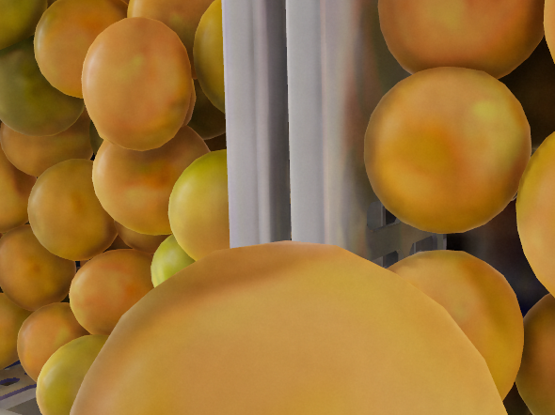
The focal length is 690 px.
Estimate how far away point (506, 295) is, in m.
0.230
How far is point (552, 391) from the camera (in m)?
0.231
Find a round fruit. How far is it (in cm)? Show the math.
Location: (453, 136)
Edge pixels: (364, 150), (531, 150)
Size in pixels = 531 - 364 = 167 px
Real size ≈ 5.7 cm
Distance from the camera = focal length * real size / size in pixels = 690 * 5.7 / 167 = 23.6 cm
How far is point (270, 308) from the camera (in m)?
0.078
